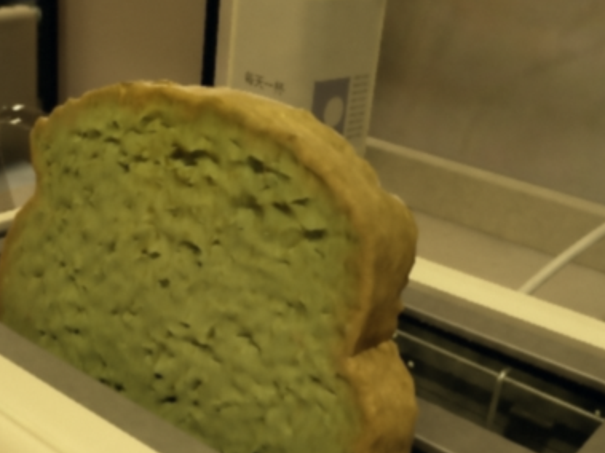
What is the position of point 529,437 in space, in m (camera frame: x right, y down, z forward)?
(0.048, 0.045, 0.196)

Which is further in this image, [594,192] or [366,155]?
[366,155]

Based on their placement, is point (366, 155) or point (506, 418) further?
point (366, 155)

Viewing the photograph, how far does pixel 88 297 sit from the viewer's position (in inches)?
7.00

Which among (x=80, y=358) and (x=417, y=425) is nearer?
(x=417, y=425)

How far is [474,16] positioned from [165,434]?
579 millimetres

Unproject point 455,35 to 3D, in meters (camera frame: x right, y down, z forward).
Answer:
(0.115, -0.144, 0.685)

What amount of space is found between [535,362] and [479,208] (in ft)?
1.67

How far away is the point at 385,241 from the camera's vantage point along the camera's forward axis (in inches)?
5.60

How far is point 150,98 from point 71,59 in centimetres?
87.8

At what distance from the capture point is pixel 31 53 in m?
1.02

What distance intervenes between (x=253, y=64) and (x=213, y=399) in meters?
0.52

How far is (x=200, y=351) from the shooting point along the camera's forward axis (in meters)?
0.16

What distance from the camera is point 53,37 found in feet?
3.25

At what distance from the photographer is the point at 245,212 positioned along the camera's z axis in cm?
15.2

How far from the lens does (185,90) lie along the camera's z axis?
0.16 metres

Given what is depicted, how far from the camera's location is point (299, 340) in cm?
15.0
